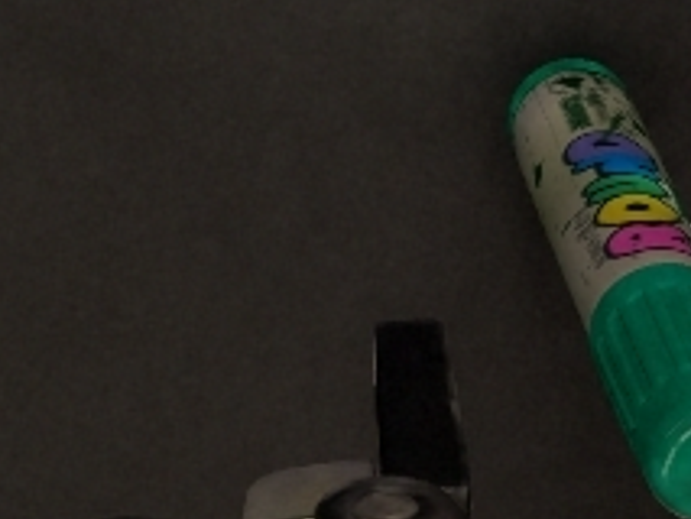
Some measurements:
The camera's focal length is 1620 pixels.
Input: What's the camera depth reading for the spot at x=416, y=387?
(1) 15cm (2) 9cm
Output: (1)
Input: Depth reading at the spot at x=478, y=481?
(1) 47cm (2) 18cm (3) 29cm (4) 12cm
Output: (3)
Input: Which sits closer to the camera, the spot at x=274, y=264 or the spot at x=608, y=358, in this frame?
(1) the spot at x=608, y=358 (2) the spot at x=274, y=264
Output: (1)
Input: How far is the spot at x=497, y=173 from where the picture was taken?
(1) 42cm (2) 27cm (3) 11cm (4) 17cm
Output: (2)
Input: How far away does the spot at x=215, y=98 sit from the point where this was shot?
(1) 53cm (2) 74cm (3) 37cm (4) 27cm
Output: (4)
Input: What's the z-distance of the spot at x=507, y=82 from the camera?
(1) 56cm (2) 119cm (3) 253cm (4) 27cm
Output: (4)
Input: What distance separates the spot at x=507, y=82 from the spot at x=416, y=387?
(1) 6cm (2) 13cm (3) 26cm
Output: (2)
